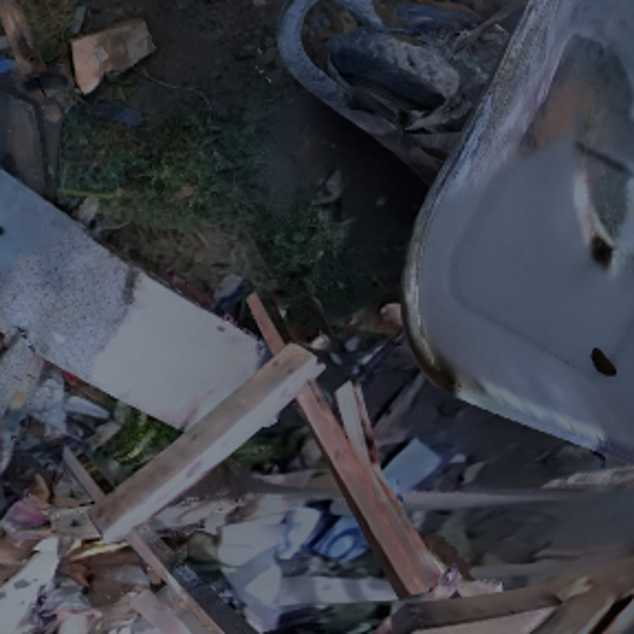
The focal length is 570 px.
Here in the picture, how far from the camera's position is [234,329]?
3.444 feet

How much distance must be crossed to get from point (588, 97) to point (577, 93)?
2.9 cm

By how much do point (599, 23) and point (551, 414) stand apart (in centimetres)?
58.6

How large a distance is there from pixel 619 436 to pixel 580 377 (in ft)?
0.44

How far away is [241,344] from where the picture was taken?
3.502ft

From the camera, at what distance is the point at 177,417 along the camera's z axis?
106.4 cm

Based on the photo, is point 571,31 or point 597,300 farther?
point 597,300

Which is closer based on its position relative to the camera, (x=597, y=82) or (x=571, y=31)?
(x=571, y=31)

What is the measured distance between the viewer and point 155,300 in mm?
961

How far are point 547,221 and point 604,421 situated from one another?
1.144 feet

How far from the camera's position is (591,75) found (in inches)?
30.38

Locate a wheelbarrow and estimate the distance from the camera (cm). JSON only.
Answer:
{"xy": [536, 318], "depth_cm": 89.2}

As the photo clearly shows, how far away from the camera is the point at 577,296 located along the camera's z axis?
92.2cm

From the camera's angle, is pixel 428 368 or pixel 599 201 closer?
pixel 428 368

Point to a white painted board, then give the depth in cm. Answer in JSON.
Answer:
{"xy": [124, 355], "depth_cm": 97.2}

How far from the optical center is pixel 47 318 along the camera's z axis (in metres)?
0.89

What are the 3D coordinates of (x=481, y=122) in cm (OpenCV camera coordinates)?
(15.9, -17.8, 50.4)

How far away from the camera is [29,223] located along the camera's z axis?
0.82m

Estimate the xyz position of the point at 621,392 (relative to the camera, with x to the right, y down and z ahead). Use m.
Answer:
(0.571, 0.173, 0.984)
